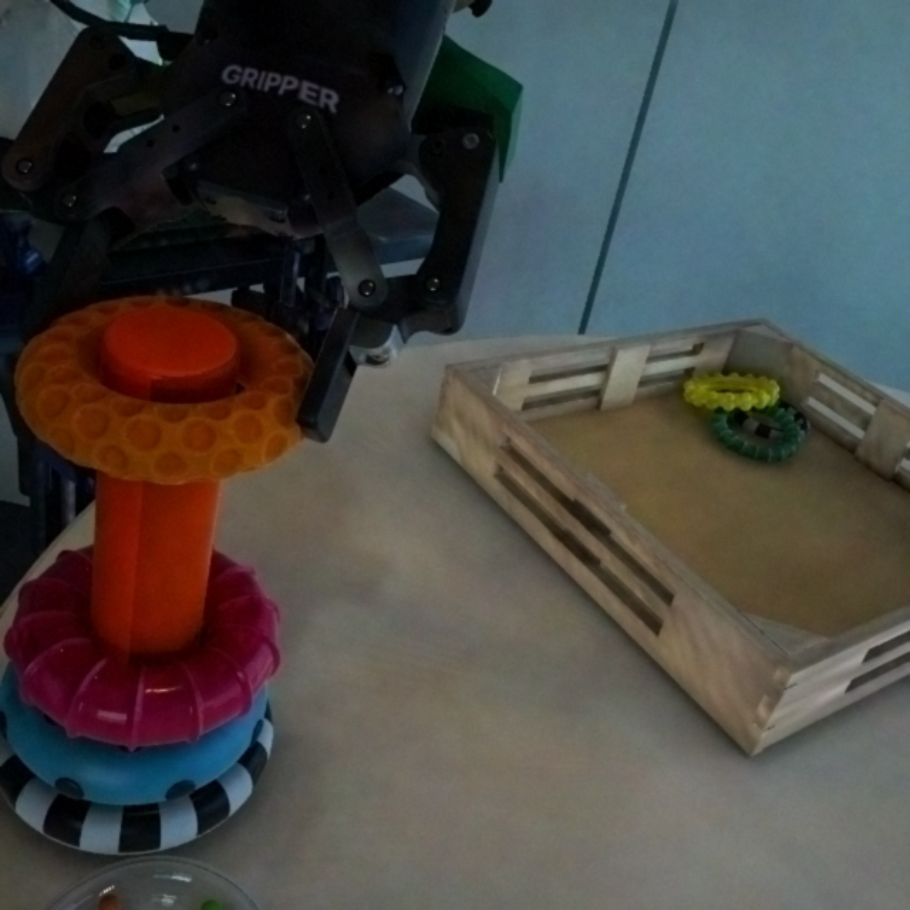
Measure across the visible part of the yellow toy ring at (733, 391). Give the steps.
True size ~ 6.5 cm
Edge pixels: (684, 391), (777, 391)
Apparent size = 777 - 684 = 93 px
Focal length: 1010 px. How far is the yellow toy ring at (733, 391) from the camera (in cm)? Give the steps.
Depth = focal length * true size / apparent size = 1010 * 6.5 / 93 = 70.6 cm
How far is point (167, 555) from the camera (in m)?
0.33
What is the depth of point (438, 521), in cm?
58.0
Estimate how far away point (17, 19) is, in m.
0.74
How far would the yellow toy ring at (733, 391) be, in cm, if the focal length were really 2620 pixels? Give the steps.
Depth = focal length * true size / apparent size = 2620 * 6.5 / 93 = 183.1 cm
